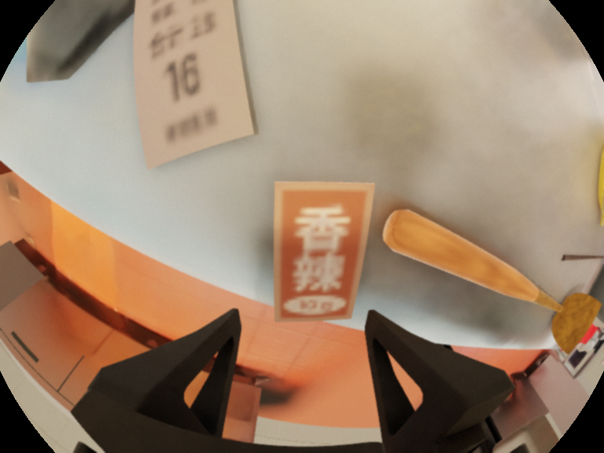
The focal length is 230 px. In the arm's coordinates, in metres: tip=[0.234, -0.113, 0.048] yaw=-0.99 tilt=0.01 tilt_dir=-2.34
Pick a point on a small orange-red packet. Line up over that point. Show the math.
Small orange-red packet: pixel (303, 230)
Going straight down, the gripper lands at: (303, 297)
Error right in the image ≈ -0.001 m
Error up in the image ≈ 0.041 m
Image right, in the arm's axes = (cos(yaw), sin(yaw)) = (cos(-0.99), sin(-0.99)) = (0.549, -0.836)
Image up, in the arm's axes = (-sin(yaw), cos(yaw)) = (0.836, 0.549)
Move = error right × image right + error up × image up = -0.001 × (0.549, -0.836) + 0.041 × (0.836, 0.549) = (0.034, 0.023) m
New position = tip + move = (0.234, -0.113) + (0.034, 0.023) = (0.268, -0.090) m
Distance to move = √(0.034² + 0.023²) = 0.041 m
Lined up before moving (within 0.02 m)? 0.041 ≥ 0.02, so no
